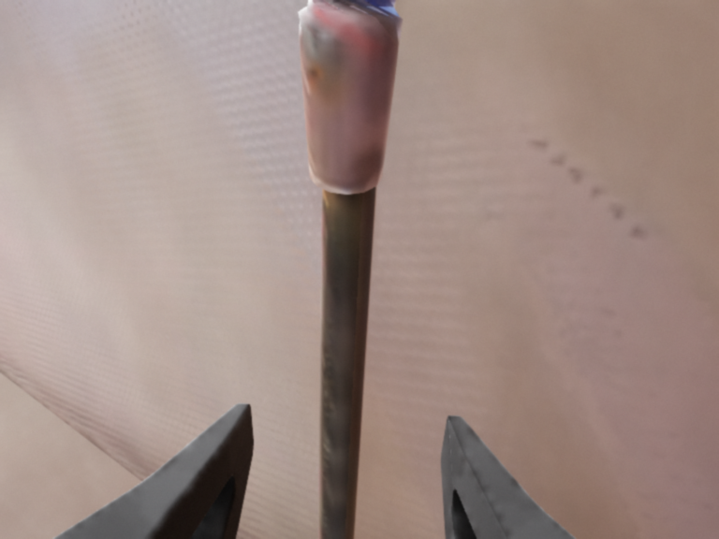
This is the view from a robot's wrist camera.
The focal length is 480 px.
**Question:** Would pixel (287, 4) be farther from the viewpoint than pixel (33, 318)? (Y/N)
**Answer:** N

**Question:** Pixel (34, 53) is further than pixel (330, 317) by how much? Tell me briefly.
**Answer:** Around 35.8 cm deeper.

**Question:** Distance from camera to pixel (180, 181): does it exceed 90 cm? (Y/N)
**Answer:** N

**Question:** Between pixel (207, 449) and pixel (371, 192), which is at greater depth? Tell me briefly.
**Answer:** It would be pixel (371, 192).

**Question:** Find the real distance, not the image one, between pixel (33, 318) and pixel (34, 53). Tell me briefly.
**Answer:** Roughly 45.7 cm in a straight line.

